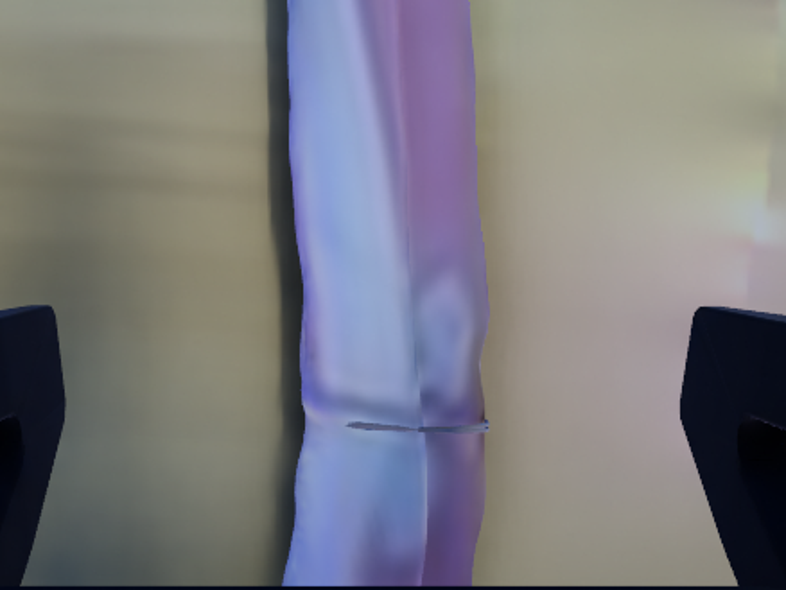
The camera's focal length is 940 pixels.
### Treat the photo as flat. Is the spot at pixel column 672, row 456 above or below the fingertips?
Below

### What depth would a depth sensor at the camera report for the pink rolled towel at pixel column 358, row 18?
18.0 cm

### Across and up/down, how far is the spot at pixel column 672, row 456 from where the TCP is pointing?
7.1 cm right; 6.9 cm down

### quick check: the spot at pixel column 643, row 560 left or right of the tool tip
Right

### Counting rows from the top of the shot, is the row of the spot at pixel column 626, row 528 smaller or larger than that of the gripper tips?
Larger

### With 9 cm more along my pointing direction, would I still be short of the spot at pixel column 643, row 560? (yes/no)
No

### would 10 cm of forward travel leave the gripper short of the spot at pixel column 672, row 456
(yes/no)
No

